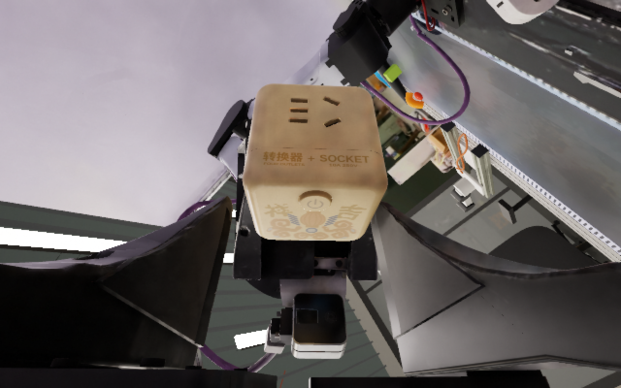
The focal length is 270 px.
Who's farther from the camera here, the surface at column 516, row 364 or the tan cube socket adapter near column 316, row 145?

The tan cube socket adapter near column 316, row 145.

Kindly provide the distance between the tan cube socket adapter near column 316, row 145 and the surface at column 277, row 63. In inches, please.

28.4 inches.

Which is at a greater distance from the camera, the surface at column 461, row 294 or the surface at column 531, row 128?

The surface at column 531, row 128.

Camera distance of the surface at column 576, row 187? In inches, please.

18.5 inches.

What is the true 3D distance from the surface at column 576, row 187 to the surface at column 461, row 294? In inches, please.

22.9 inches.

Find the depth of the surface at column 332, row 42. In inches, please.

16.4 inches.

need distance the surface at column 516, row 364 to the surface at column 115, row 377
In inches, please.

2.6 inches.

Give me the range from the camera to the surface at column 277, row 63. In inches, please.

29.2 inches.

